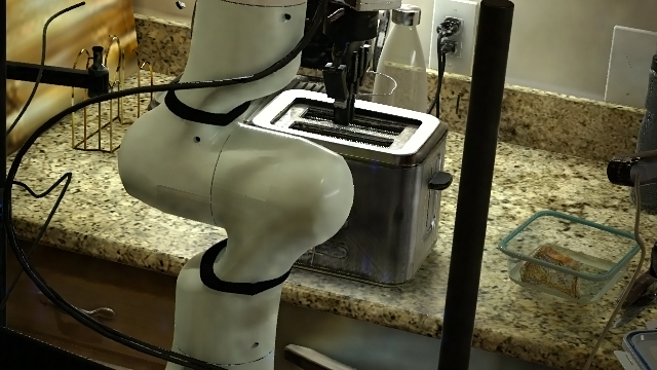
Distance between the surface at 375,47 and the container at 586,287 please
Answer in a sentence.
I get 0.64 m.
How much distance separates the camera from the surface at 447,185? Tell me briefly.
Roughly 2.14 m.
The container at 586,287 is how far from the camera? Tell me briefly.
Roughly 2.12 m.
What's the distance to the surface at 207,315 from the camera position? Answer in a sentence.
Its depth is about 1.66 m.
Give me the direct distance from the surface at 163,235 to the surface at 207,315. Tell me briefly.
Approximately 0.62 m.
